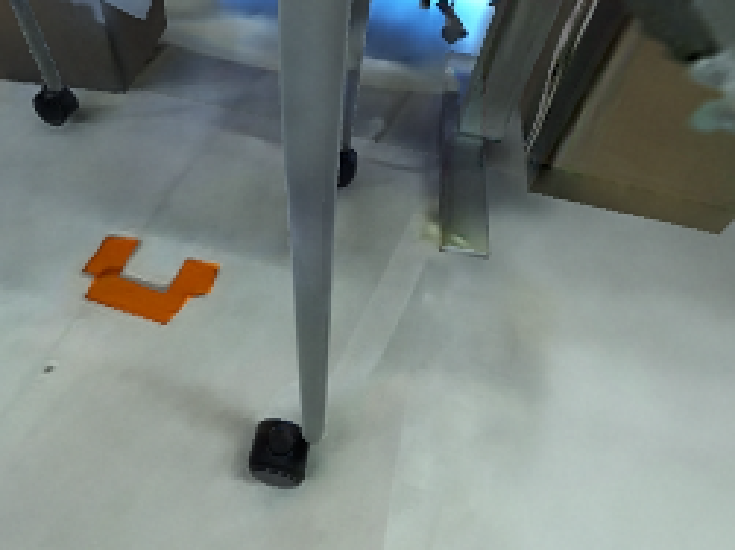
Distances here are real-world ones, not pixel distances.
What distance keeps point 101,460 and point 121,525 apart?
0.063 metres

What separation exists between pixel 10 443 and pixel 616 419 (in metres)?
0.623

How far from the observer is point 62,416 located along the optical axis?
43.6 cm

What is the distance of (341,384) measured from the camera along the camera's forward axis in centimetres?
51.7

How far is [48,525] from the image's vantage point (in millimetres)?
378

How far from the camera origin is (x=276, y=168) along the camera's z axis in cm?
74.7

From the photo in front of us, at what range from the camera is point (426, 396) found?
0.528 metres

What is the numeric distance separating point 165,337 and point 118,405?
0.286 feet

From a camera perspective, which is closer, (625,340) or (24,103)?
(625,340)

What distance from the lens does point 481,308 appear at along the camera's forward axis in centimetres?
62.7

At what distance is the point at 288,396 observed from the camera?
49.6cm

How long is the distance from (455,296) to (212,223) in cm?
34.6

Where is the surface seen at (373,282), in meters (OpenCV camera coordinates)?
(0.003, 0.010, 0.624)

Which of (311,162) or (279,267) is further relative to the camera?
(279,267)

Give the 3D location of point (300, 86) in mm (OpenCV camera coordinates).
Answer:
(-25, -68, 167)

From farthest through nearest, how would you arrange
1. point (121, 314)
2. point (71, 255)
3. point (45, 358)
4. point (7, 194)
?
point (7, 194), point (71, 255), point (121, 314), point (45, 358)

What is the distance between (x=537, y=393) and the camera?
55.8 cm

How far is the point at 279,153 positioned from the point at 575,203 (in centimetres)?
49.7

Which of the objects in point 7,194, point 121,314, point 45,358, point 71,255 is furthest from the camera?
point 7,194

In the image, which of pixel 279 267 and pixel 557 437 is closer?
pixel 557 437

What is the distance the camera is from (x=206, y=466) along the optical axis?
434 mm

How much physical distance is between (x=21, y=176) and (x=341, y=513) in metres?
0.630

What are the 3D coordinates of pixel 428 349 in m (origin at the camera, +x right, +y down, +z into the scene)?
(0.068, 0.089, 0.570)
